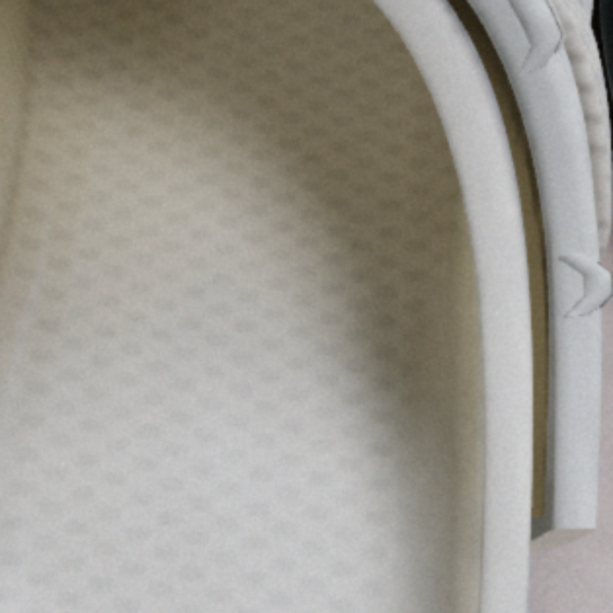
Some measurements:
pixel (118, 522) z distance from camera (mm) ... 152
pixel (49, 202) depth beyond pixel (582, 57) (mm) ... 53
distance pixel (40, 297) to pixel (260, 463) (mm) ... 39
